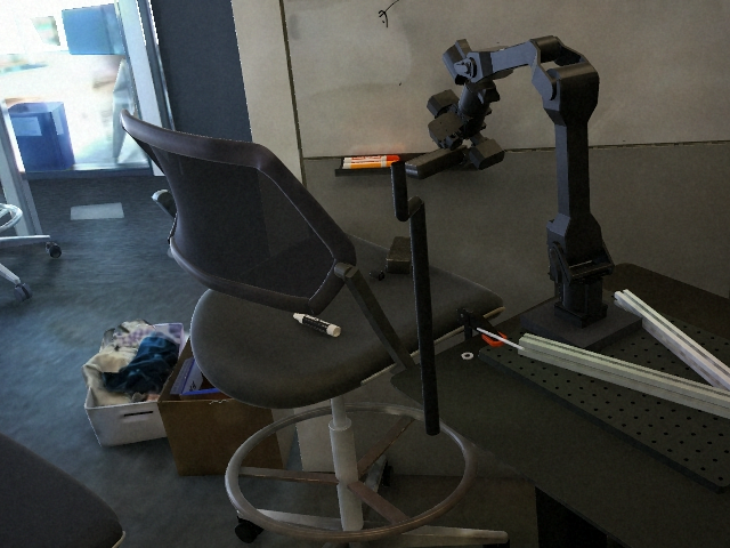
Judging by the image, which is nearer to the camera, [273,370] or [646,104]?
[273,370]

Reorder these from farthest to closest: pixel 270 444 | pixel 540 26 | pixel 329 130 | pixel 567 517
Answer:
pixel 270 444 > pixel 329 130 > pixel 540 26 > pixel 567 517

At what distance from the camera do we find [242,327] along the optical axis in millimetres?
1565

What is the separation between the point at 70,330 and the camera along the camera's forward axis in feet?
10.268

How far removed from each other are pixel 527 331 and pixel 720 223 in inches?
25.73

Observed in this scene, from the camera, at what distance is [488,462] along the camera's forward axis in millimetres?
2196

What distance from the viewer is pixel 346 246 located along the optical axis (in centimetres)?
124.9

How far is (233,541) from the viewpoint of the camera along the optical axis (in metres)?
2.083

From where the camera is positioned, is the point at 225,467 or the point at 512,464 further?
the point at 225,467

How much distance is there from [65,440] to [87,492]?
4.766ft

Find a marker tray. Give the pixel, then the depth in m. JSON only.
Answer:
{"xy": [355, 172], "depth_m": 1.785}

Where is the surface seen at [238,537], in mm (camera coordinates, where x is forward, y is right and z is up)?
(2074, -314, -656)

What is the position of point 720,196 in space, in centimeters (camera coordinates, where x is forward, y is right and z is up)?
(177.8, 75.3, 16.3)

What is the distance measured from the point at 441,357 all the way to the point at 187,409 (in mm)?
1042

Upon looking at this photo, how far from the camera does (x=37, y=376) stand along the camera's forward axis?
2.860 meters

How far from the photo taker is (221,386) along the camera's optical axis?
1.468 m

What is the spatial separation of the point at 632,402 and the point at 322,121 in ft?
3.062

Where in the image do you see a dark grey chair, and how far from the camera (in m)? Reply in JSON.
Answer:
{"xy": [245, 216], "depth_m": 1.276}

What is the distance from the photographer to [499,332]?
1.405m
